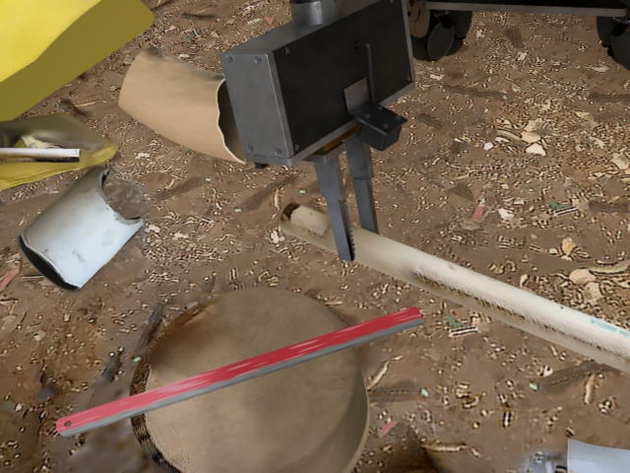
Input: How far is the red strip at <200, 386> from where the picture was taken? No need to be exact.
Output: 62 centimeters.
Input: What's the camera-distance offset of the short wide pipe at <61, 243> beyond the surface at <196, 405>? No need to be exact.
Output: 16 centimeters.
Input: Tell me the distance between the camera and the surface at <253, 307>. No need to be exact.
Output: 67 centimeters.
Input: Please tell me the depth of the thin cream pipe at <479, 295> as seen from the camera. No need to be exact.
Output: 58 centimeters.
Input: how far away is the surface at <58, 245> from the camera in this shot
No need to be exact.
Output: 77 centimeters.
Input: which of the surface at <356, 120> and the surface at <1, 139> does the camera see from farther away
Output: The surface at <1, 139>.
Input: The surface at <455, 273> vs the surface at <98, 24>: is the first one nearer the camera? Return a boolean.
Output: True
